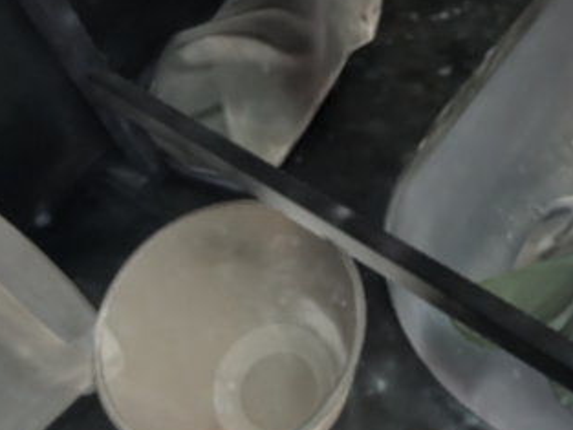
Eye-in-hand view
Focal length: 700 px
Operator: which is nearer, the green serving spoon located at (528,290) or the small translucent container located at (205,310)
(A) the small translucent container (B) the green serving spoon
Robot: (A) the small translucent container
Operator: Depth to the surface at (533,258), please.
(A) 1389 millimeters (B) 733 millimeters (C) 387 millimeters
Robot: (C) 387 millimeters
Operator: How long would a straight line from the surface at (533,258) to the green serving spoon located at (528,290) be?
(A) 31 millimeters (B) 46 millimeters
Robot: (A) 31 millimeters
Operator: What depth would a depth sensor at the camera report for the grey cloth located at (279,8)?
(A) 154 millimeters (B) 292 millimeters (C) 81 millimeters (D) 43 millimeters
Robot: (B) 292 millimeters
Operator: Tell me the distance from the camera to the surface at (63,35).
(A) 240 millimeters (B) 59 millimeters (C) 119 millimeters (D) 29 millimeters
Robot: (A) 240 millimeters
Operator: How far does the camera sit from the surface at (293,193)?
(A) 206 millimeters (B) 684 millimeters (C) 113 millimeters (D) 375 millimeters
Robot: (A) 206 millimeters
